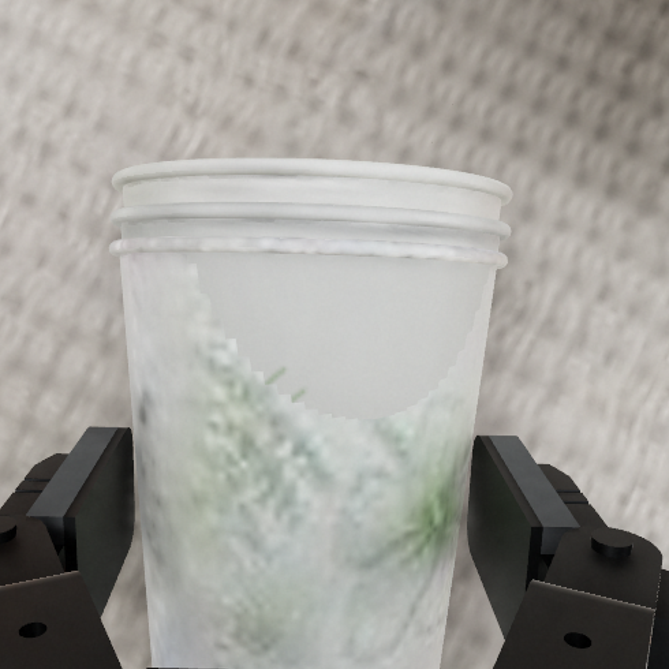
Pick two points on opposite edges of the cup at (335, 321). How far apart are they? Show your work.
Real size ≈ 2.3 cm
Endpoints: (331, 413), (338, 255)
Size in pixels = sqrt((338 - 331)^2 + (413 - 255)^2) = 158 px
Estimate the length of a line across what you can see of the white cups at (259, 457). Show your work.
Real size ≈ 5.5 cm
Endpoints: (135, 454), (468, 464)
Size in pixels = sqrt((468 - 135)^2 + (464 - 454)^2) = 333 px
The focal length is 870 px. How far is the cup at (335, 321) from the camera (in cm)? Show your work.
Distance from the camera = focal length * real size / size in pixels = 870 * 2.3 / 158 = 12.7 cm
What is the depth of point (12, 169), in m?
0.196
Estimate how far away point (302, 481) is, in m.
0.130
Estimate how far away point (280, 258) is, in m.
0.125
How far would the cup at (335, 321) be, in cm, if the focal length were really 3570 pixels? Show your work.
Distance from the camera = focal length * real size / size in pixels = 3570 * 2.3 / 158 = 52.0 cm
